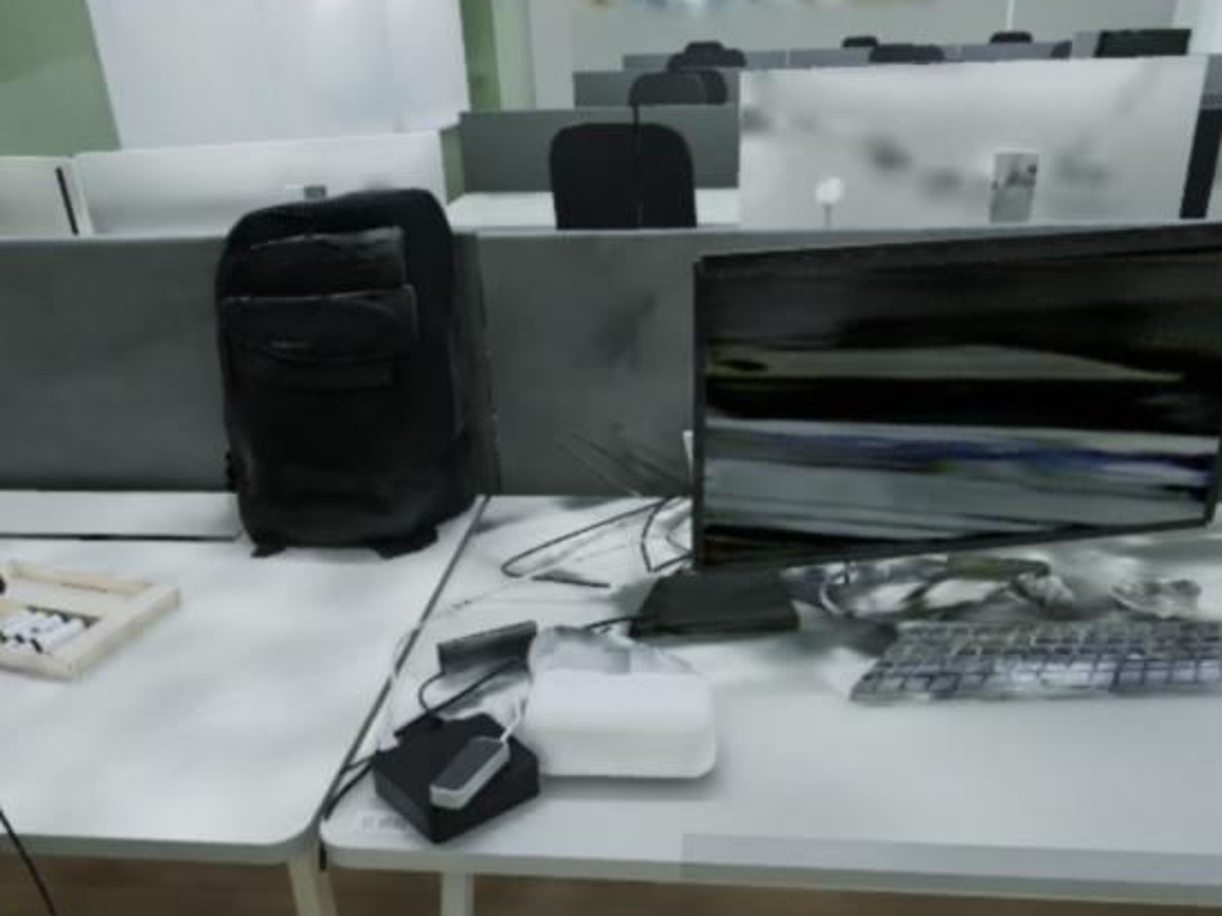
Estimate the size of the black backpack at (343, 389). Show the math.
Physical size ≈ 47.8 cm
Opposite edges: (326, 196), (358, 549)
Apparent size = sqrt((358 - 326)^2 + (549 - 196)^2) = 354 px
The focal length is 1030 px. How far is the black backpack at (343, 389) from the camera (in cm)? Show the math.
Distance from the camera = focal length * physical size / apparent size = 1030 * 47.8 / 354 = 139.1 cm
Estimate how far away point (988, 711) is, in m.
1.087
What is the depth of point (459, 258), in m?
1.486
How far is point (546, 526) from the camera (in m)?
1.515
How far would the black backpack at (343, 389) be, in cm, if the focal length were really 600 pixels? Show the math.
Distance from the camera = focal length * physical size / apparent size = 600 * 47.8 / 354 = 81.0 cm
